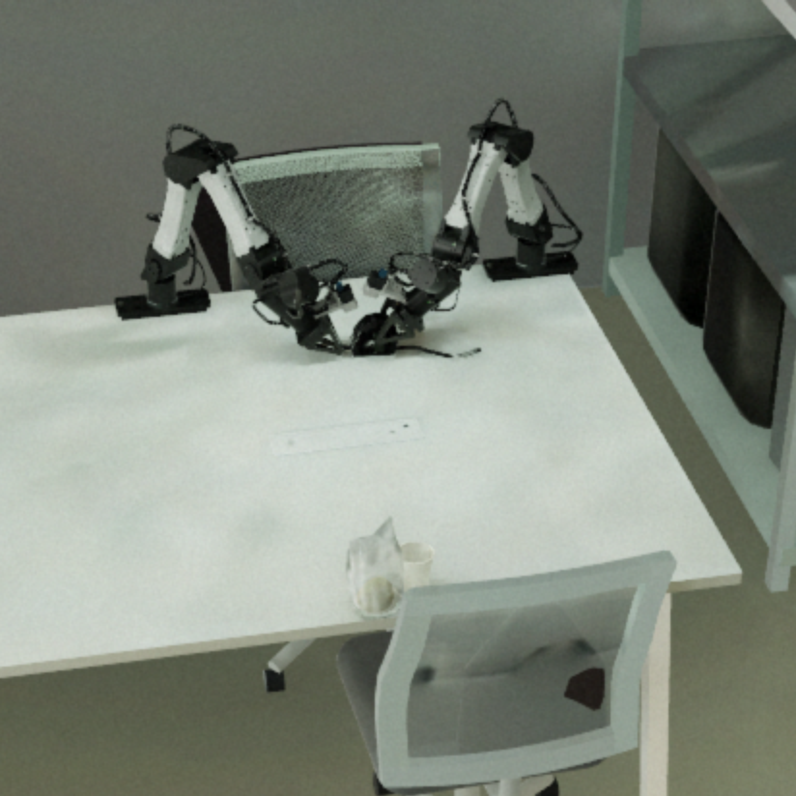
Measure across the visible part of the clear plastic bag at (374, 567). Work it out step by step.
True size ≈ 10.0 cm
Edge pixels: (345, 567), (403, 567)
Size in pixels = 403 - 345 = 58 px
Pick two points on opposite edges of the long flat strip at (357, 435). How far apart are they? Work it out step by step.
True size ≈ 29.7 cm
Edge pixels: (270, 445), (420, 428)
Size in pixels = √((420 - 270)² + (445 - 428)²) = 151 px
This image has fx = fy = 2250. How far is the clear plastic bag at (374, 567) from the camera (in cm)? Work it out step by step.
Distance from the camera = focal length · true size / size in pixels = 2250 · 10.0 / 58 = 387.9 cm
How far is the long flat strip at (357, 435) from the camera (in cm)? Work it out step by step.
Distance from the camera = focal length · true size / size in pixels = 2250 · 29.7 / 151 = 442.5 cm
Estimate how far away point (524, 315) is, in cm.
470.9
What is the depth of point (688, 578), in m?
3.974
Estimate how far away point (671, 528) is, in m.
4.095
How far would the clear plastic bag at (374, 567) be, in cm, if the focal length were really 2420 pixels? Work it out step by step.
Distance from the camera = focal length · true size / size in pixels = 2420 · 10.0 / 58 = 417.2 cm
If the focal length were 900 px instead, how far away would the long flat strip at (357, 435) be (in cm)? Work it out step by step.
Distance from the camera = focal length · true size / size in pixels = 900 · 29.7 / 151 = 177.0 cm
